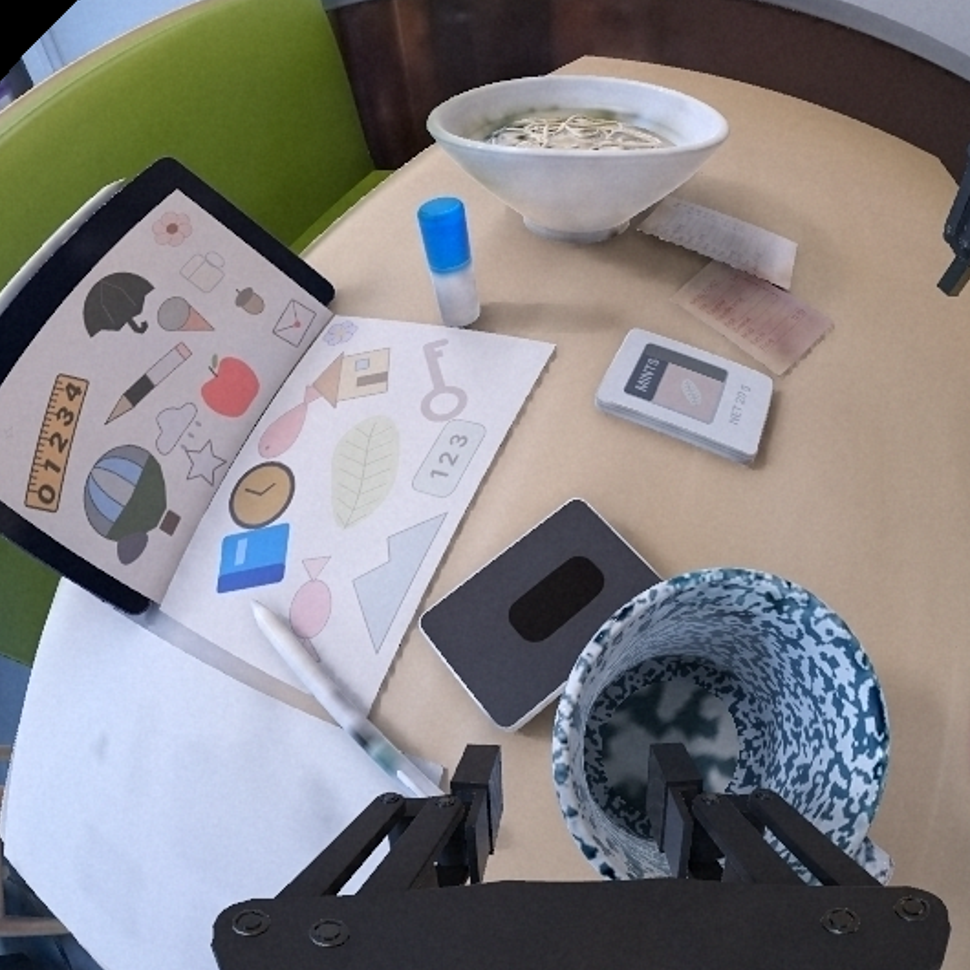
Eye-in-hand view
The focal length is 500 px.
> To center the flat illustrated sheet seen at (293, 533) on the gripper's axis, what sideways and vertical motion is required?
137 millimetres left, 58 millimetres up
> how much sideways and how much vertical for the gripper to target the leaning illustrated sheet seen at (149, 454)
231 millimetres left, 102 millimetres up
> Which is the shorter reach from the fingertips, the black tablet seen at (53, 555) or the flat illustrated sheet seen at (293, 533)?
the flat illustrated sheet
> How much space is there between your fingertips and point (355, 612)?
about 143 millimetres
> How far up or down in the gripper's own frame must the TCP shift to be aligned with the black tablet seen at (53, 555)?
48 millimetres up
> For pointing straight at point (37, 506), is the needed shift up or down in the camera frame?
up
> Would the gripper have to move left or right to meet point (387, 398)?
left
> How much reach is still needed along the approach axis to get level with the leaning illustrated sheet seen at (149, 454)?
about 102 millimetres
